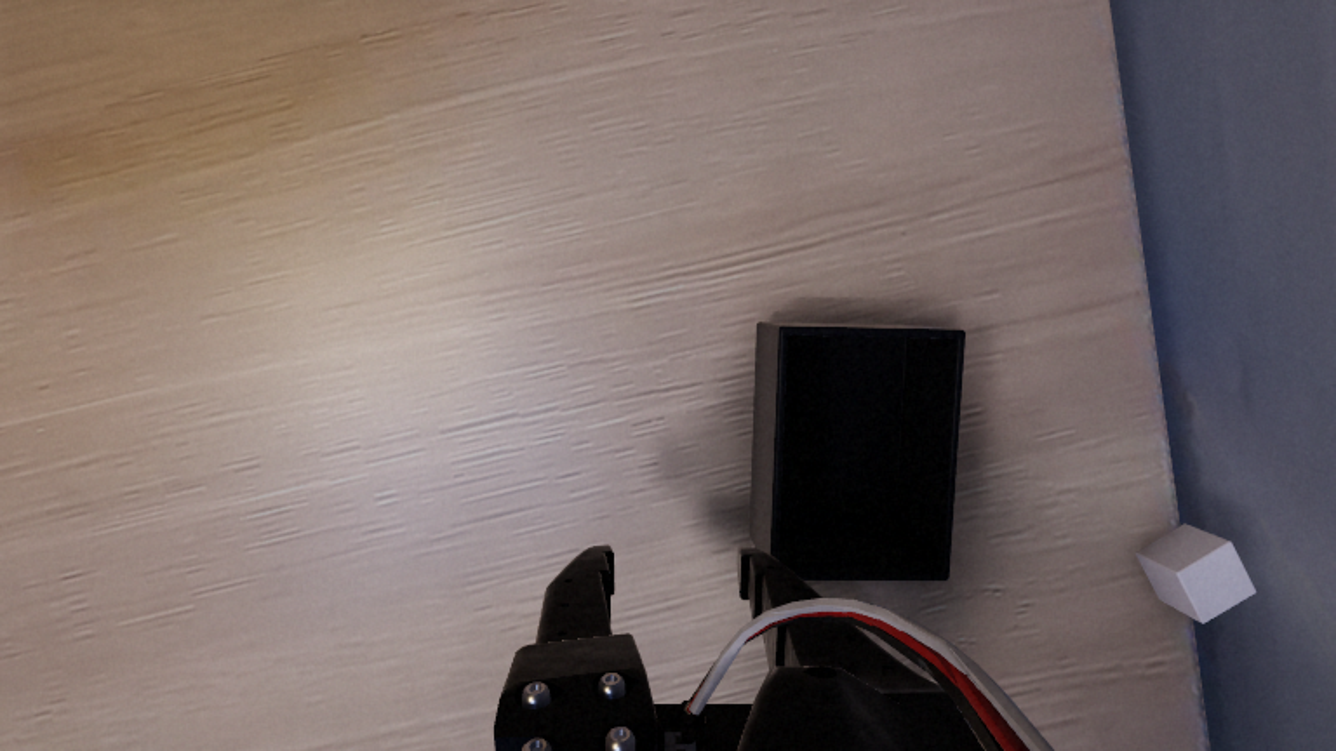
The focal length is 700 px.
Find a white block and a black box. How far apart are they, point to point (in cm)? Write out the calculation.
White block: pixel (1190, 578), depth ≈ 21.8 cm
Black box: pixel (842, 468), depth ≈ 22.7 cm
Gap in the image plane ≈ 11.0 cm
Depth gap = 22.7 - 21.8 = 0.9 cm
Total distance = sqrt(gap in the image plane^2 + depth gap^2) = sqrt(11.0^2 + 0.9^2) = 11.0 cm
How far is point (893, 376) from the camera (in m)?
0.224
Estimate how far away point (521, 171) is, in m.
0.215
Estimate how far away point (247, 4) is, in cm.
20.7
